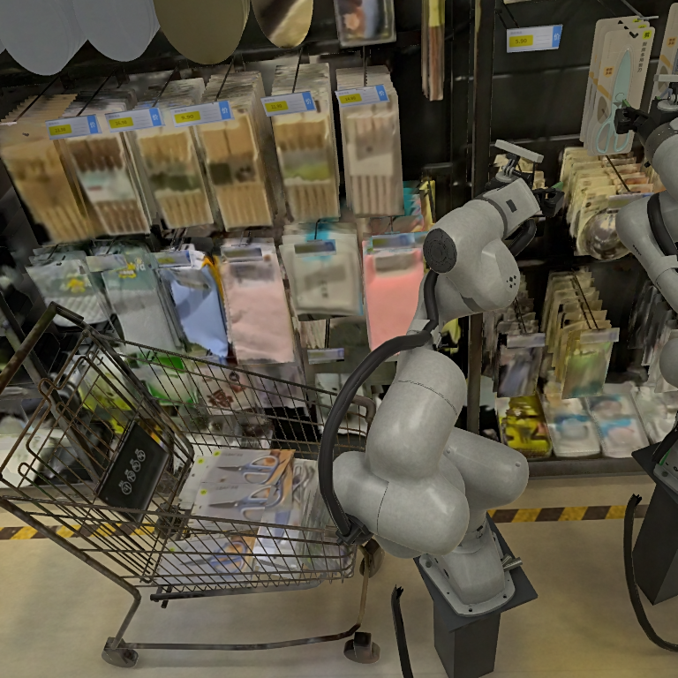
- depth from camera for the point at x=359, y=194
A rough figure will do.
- Maybe 1.6 m.
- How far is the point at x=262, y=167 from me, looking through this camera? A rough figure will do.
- It's roughly 1.5 m from the lens.
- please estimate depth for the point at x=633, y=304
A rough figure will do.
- Around 2.0 m.
